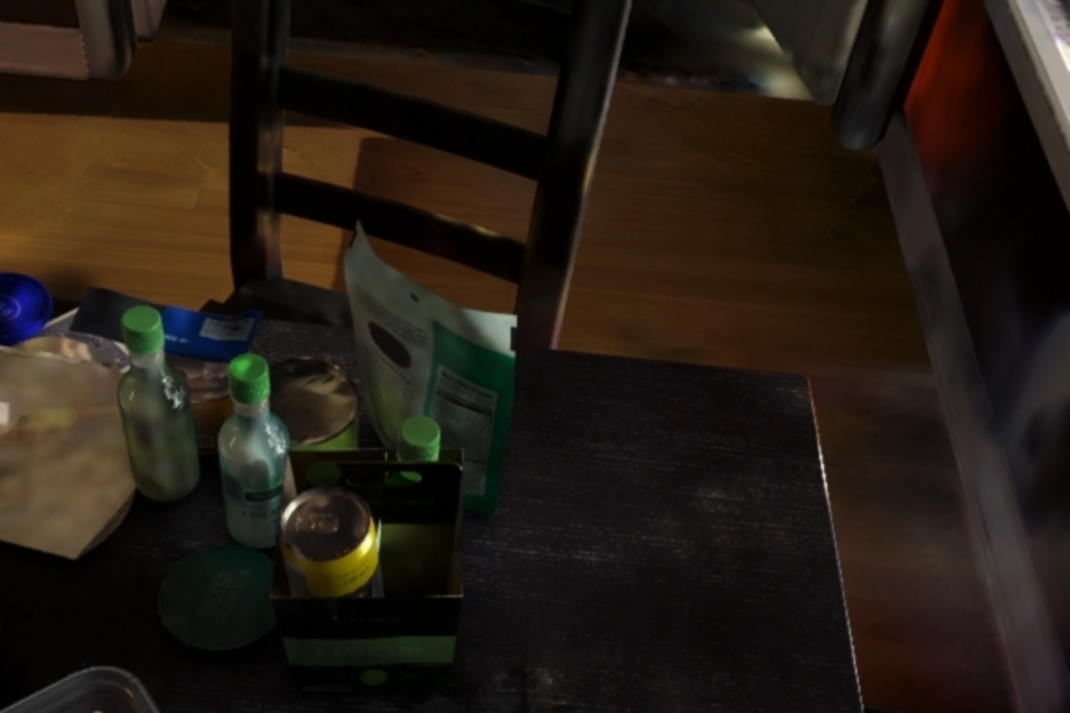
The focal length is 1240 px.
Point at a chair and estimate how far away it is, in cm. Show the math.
Position in the image: (509, 149)
Edges: (228, 137), (593, 175)
Size in the image = √((593 - 228)² + (175 - 137)²) = 367 px
Physical size ≈ 41.3 cm
Distance from the camera = focal length · physical size / size in the image = 1240 · 41.3 / 367 = 139.5 cm
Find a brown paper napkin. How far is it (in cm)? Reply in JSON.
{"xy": [14, 431], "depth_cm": 93.3}
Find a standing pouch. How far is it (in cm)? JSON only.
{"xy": [412, 347], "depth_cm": 83.2}
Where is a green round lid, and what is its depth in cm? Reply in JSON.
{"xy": [206, 586], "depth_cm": 85.6}
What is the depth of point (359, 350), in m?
0.900
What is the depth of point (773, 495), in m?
0.958
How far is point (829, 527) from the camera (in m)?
0.942
